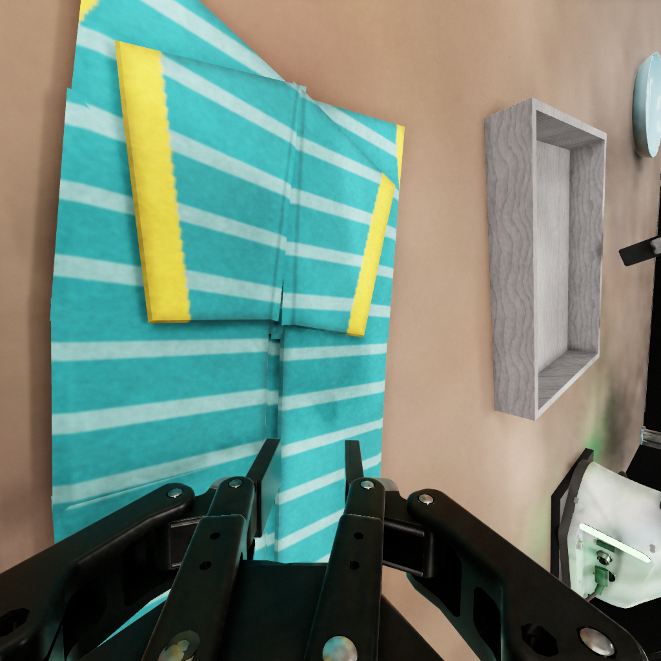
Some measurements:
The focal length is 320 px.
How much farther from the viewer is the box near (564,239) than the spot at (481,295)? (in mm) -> Approximately 117 mm.
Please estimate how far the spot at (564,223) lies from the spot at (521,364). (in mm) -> About 238 mm.
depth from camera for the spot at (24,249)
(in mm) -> The spot at (24,249) sits about 113 mm away.
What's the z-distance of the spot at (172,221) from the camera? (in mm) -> The depth is 128 mm.
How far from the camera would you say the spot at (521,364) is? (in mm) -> I'd say 315 mm.
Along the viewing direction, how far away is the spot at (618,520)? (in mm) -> Estimated at 458 mm.
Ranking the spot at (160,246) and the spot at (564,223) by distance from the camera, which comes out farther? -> Probably the spot at (564,223).
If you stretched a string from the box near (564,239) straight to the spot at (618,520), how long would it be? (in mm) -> It's about 401 mm.
